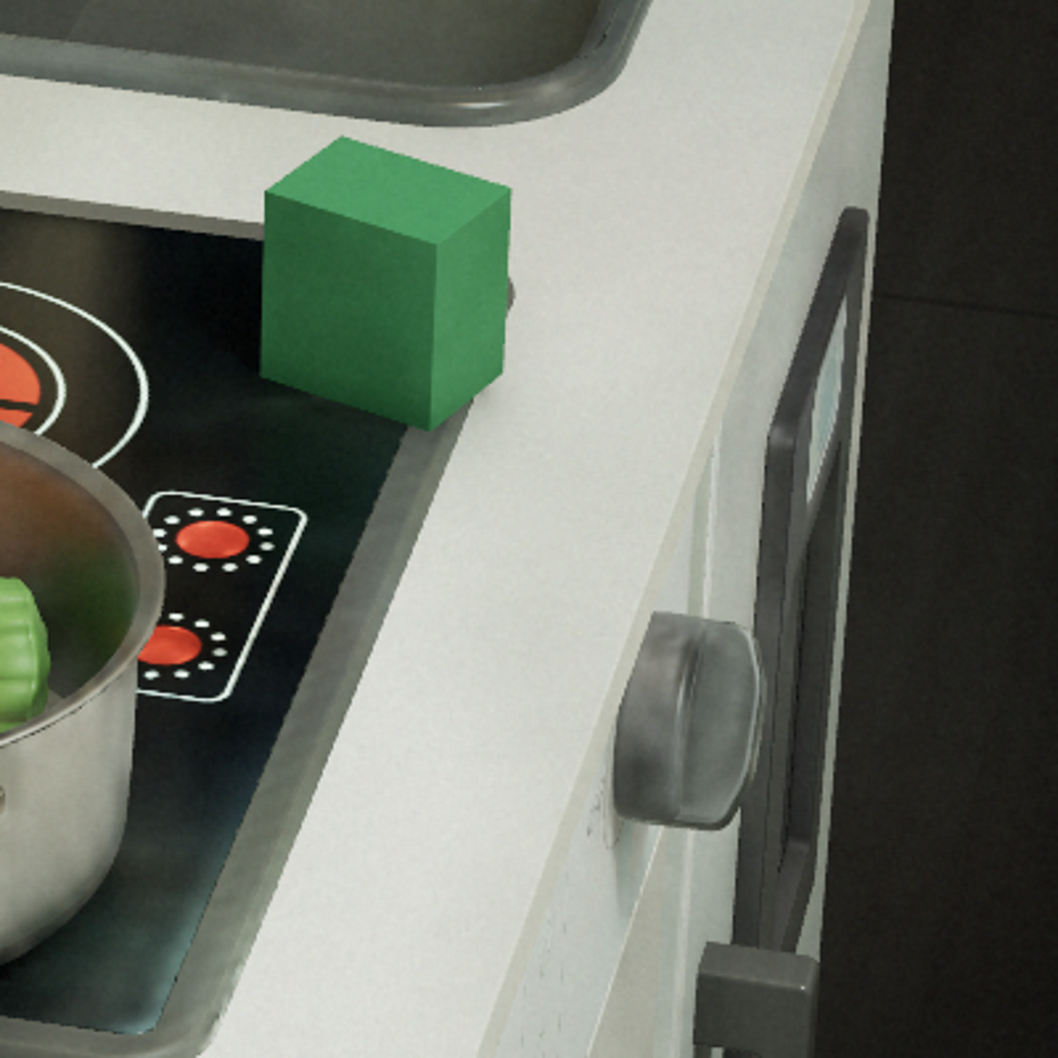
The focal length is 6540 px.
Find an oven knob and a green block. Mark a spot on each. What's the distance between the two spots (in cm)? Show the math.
Oven knob: at (673, 681), depth ≈ 122.4 cm
Green block: at (416, 257), depth ≈ 117.9 cm
Offset across the image ≈ 9.2 cm
Depth offset = 122.4 - 117.9 = 4.5 cm
Total distance = sqrt(offset across the image^2 + depth offset^2) = sqrt(9.2^2 + 4.5^2) = 10.2 cm
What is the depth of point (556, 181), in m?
1.288
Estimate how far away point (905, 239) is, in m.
2.450
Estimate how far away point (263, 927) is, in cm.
106.2
